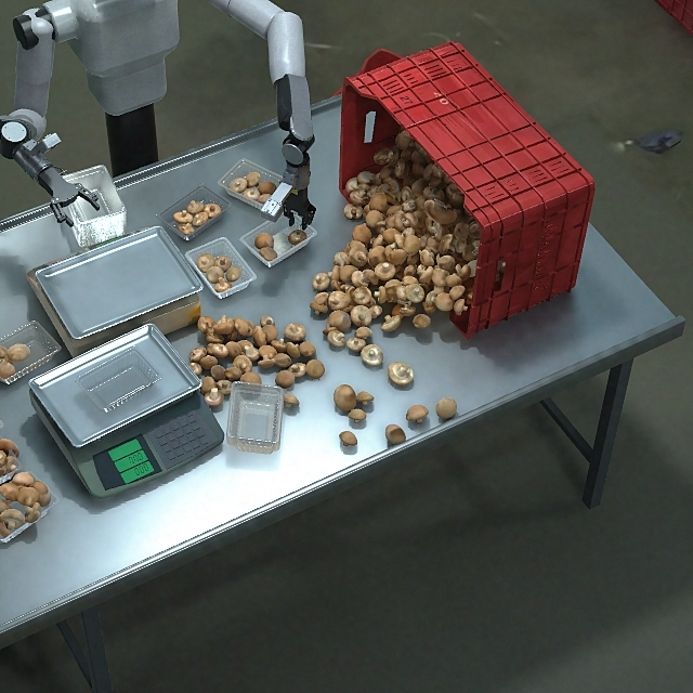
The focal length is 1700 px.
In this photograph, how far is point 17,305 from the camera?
162.68 inches

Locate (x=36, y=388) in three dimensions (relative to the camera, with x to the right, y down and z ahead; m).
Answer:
(-0.699, 0.094, 3.829)

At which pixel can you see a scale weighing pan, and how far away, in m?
(99, 304), 3.999 m

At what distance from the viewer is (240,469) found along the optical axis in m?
3.83

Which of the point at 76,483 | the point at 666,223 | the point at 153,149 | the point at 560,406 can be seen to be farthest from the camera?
the point at 666,223

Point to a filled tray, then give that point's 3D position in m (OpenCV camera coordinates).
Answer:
(204, 197), at (-0.366, -0.383, 4.366)

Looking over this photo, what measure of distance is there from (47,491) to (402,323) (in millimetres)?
961

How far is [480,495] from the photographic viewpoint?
15.496ft

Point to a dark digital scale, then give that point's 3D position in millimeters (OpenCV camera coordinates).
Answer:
(153, 436), at (-432, 202, 3797)

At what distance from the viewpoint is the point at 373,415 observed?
12.913ft

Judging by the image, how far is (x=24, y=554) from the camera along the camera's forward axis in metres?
3.67

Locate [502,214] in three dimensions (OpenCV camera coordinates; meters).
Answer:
(0.353, -0.297, 3.832)

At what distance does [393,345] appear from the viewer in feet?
13.36

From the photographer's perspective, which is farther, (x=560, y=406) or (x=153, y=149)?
(x=560, y=406)

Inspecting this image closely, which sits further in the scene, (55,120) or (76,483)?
(55,120)

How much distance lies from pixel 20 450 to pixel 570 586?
1.56 meters

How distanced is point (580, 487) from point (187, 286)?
1.36 m

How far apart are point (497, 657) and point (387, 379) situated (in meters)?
0.88

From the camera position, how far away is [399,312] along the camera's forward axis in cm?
410.3

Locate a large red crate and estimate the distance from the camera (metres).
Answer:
(452, 83), 4.111 metres

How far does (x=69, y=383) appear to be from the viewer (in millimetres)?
3849
